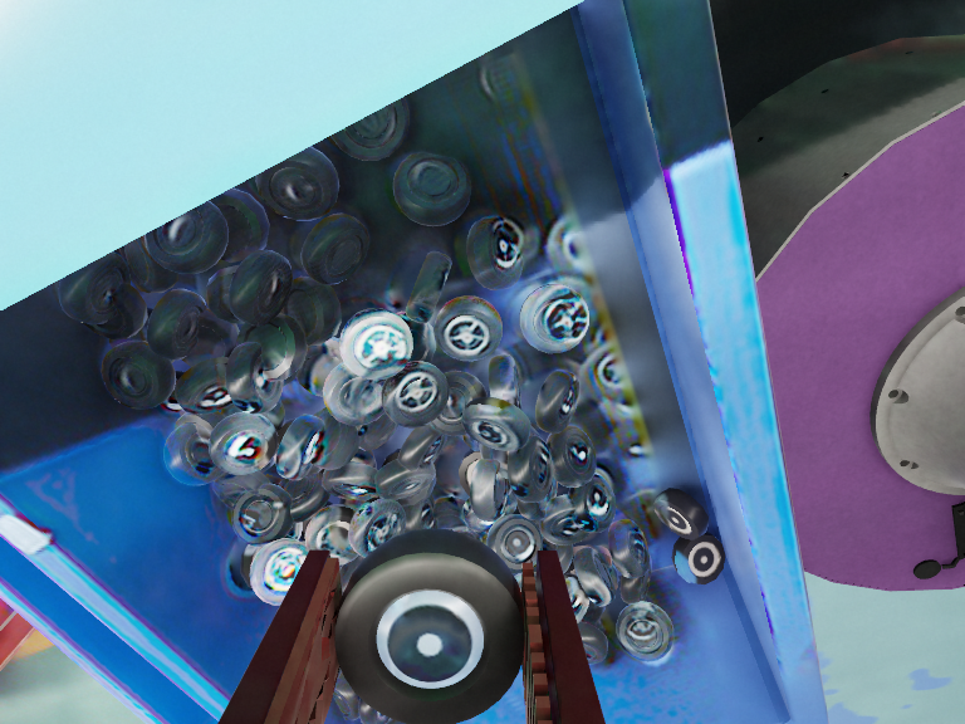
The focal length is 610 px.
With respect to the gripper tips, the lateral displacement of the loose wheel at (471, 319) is 0.4 cm right.
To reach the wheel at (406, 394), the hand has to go left.
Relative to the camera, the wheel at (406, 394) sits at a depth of 29.8 cm.
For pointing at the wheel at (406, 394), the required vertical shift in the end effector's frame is down.
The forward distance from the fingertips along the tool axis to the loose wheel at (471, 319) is 19.2 cm.
